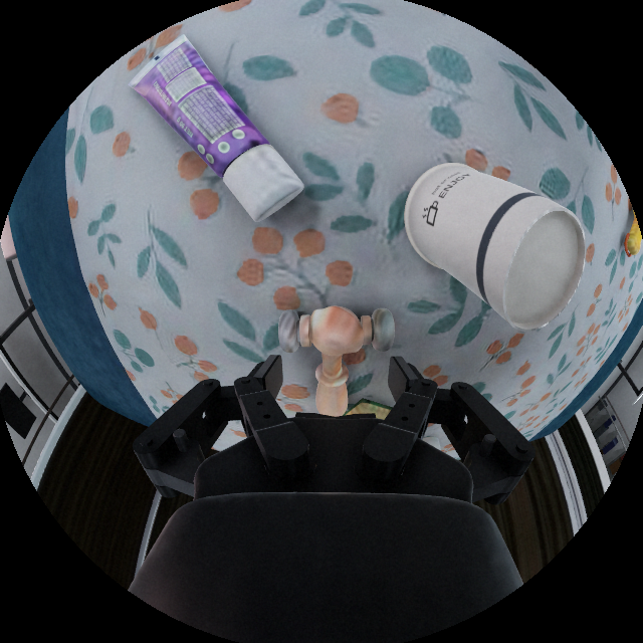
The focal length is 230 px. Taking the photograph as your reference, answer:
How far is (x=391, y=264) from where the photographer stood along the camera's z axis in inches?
5.73

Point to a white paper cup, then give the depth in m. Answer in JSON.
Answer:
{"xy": [459, 217], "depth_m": 0.076}

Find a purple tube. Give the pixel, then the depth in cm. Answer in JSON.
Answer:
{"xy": [185, 113], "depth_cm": 6.6}

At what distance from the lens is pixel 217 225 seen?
0.133 metres

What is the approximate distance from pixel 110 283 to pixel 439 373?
35.1cm

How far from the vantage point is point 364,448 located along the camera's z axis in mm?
52

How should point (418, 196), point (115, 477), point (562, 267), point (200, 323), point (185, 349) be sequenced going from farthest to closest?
point (115, 477) → point (185, 349) → point (200, 323) → point (418, 196) → point (562, 267)

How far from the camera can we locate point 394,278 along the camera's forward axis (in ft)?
0.497

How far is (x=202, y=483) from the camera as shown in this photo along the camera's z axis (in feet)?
0.148

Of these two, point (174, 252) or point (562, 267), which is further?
point (174, 252)

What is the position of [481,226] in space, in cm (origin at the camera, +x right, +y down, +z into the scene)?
(5.8, -3.5, 6.4)

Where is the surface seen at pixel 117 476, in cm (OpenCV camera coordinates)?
(-69.4, 52.7, 41.9)

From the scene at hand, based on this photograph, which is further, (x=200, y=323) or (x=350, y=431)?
(x=200, y=323)

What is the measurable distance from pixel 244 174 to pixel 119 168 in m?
0.131

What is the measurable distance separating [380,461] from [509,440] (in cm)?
5.0

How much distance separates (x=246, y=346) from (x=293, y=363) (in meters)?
0.046

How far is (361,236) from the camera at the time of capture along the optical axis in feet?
0.445

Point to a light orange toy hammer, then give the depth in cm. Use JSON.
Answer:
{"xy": [339, 325], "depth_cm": 14.2}

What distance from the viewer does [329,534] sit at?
17 mm

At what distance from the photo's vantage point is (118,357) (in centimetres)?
22.7
